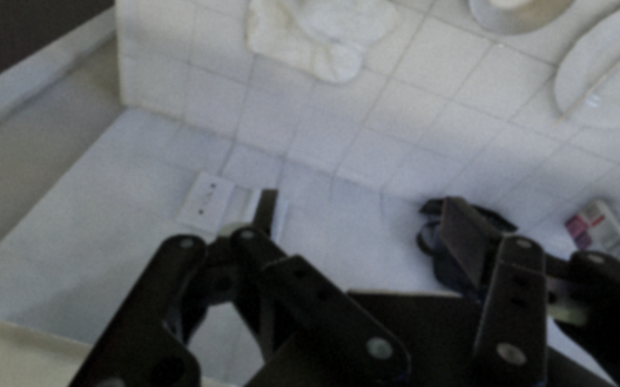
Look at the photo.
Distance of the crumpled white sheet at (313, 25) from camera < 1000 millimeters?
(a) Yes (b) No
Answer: (a)
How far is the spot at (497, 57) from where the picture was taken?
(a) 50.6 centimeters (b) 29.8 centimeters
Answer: (a)
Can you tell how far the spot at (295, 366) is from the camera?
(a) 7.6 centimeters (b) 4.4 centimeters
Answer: (a)
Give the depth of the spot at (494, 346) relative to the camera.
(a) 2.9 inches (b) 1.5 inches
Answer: (a)
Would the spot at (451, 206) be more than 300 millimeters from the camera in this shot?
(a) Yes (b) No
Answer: (b)
